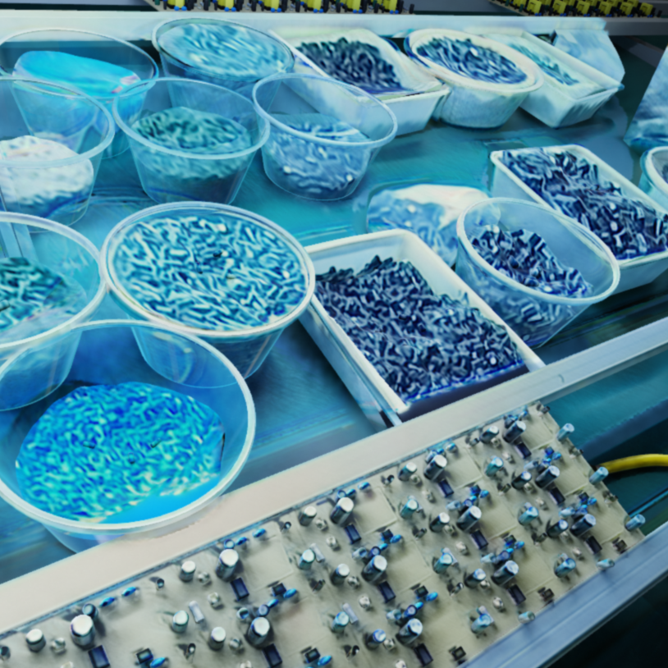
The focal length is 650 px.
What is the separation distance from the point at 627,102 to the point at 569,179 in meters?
0.56

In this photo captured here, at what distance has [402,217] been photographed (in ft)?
2.13

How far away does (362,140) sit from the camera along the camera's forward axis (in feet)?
2.42

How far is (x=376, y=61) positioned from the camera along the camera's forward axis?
2.967ft

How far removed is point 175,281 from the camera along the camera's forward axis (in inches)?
17.75

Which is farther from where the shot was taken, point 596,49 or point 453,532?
point 596,49

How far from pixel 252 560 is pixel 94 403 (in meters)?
0.16

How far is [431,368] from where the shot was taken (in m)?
0.50

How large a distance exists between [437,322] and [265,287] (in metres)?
0.16

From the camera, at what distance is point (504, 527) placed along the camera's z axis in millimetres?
378

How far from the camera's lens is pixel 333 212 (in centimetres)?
69.8

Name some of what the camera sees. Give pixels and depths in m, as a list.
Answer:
- beige circuit board panel [436,533]: 0.363 m
- metal rail [159,548]: 0.314 m

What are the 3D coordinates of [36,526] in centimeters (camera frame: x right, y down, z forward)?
(-17.7, 11.5, 38.6)

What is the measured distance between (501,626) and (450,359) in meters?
0.21

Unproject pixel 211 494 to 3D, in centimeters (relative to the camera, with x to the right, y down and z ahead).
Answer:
(-6.3, 8.3, 33.3)

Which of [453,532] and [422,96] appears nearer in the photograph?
[453,532]

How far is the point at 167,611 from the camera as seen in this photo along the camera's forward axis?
11.75 inches
